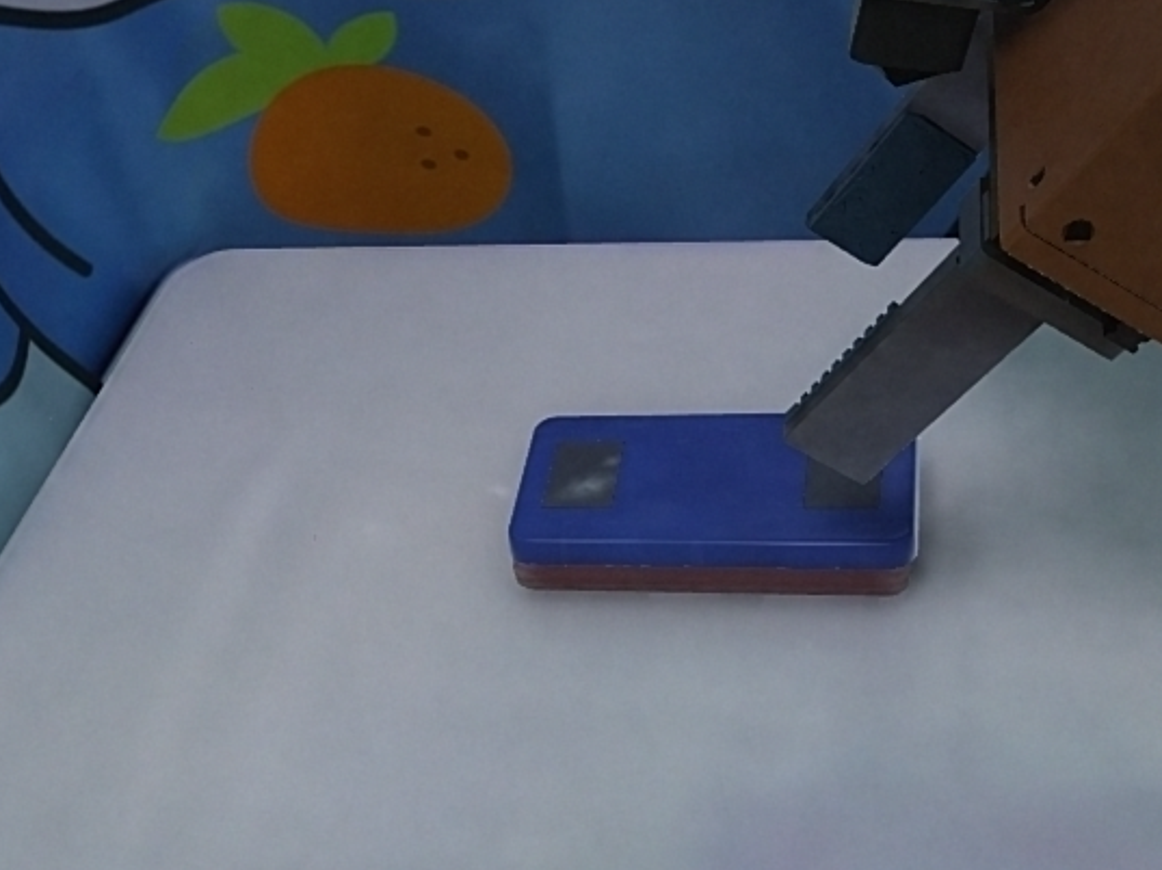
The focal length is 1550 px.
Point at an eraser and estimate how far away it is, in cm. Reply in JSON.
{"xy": [596, 503], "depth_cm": 44.3}
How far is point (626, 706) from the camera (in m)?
0.421
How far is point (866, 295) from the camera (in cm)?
51.8
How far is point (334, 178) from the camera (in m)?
0.646
